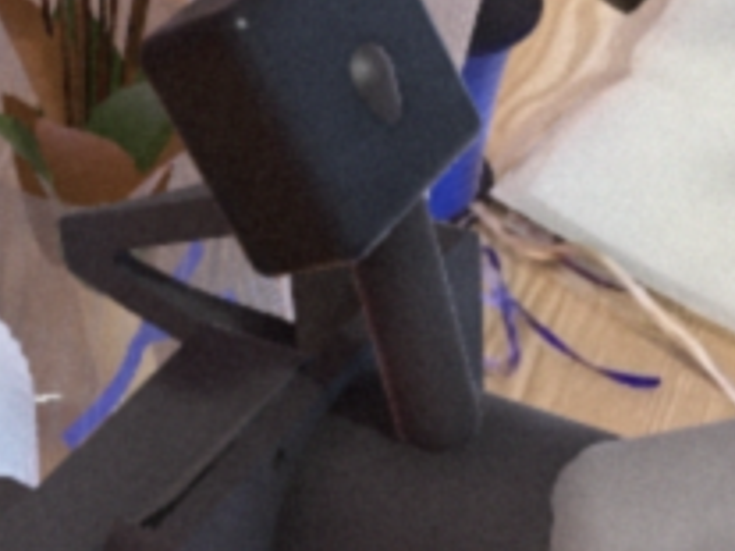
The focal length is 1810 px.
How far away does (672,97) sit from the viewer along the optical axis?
85.0 centimetres

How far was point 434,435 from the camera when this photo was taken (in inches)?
11.56

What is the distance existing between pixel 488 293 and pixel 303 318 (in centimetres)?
37.9

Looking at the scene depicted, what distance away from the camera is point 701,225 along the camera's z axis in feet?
2.596

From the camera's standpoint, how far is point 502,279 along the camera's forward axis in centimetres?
74.8

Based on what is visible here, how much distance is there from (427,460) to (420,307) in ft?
0.092

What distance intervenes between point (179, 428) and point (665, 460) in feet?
0.255

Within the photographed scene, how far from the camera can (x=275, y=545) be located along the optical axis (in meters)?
0.300

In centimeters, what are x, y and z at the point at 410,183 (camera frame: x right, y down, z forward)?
(0.6, -1.4, 27.0)

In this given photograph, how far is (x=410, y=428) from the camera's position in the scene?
0.295 meters

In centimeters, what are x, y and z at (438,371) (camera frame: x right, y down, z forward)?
(1.1, 1.5, 28.8)

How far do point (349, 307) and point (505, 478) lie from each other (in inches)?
3.37

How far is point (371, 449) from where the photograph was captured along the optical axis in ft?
0.980

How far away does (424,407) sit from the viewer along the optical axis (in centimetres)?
29.1
